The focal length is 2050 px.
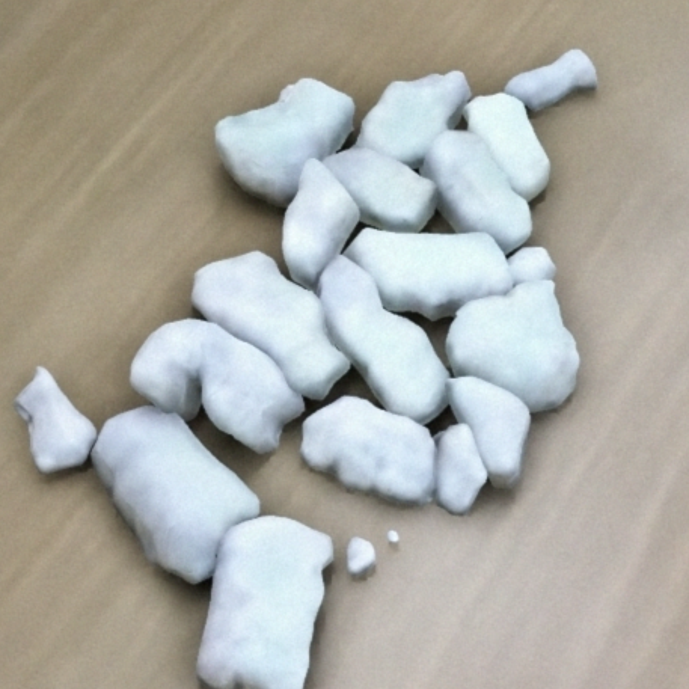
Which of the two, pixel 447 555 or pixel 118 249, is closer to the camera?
pixel 447 555

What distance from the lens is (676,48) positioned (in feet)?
1.236

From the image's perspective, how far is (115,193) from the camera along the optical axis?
1.172 ft

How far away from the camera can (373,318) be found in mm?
332

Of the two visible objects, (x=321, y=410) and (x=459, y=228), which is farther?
(x=459, y=228)

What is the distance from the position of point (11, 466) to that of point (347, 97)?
0.088 metres

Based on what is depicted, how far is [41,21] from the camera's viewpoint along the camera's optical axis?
0.382m

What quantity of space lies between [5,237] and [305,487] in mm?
72

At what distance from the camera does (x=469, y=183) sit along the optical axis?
347 millimetres

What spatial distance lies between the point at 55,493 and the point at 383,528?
5.2 centimetres

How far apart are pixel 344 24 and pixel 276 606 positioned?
12.6 cm

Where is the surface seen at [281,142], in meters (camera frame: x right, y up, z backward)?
(-0.011, 0.034, -0.351)

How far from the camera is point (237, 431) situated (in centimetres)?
31.7

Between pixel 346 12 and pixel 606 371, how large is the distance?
0.303 feet

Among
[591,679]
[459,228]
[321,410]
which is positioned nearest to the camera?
[591,679]

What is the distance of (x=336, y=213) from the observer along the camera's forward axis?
34.1 centimetres

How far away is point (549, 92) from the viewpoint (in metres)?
0.367

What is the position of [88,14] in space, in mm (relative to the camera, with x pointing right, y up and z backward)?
(-47, 61, -383)

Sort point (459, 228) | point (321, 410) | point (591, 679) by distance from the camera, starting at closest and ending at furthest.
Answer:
1. point (591, 679)
2. point (321, 410)
3. point (459, 228)

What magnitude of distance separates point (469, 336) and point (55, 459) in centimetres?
6.8

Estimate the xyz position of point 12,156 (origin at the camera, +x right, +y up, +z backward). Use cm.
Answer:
(-5.8, 3.3, -36.2)

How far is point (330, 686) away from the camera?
301 mm

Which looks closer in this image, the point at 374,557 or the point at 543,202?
the point at 374,557
